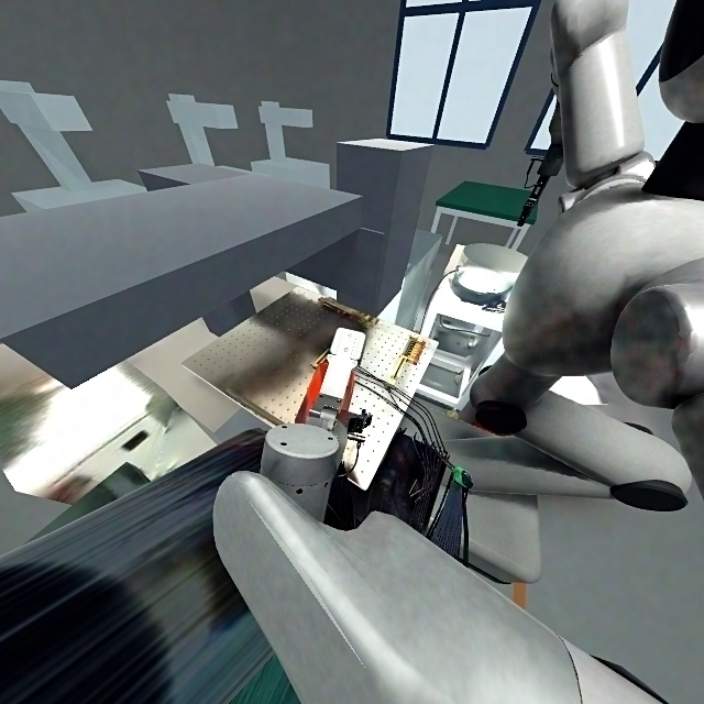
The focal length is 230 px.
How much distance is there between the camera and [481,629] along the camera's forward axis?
10.7 cm

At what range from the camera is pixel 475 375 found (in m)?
1.114

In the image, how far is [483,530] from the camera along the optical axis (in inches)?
30.96

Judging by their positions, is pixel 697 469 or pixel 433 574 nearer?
pixel 433 574

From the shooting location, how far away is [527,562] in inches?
28.93

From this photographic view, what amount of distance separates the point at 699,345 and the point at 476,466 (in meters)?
0.736

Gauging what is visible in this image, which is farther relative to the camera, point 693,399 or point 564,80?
point 564,80

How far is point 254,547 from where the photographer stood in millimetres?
128

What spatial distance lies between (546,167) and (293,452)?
105.7 cm

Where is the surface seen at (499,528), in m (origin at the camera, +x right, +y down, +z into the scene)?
(0.509, 0.607, 0.793)

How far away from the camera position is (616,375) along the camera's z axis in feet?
0.784

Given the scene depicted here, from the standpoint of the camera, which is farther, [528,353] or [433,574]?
[528,353]

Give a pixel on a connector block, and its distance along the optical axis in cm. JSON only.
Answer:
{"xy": [413, 345], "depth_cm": 72.4}

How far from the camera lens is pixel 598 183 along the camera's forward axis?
1.389 feet

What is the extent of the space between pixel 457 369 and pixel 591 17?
1483mm

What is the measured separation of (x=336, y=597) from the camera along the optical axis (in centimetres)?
10.2

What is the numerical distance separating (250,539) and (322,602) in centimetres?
5.3

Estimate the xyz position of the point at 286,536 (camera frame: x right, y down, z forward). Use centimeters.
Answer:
(-3.4, 9.6, 12.0)
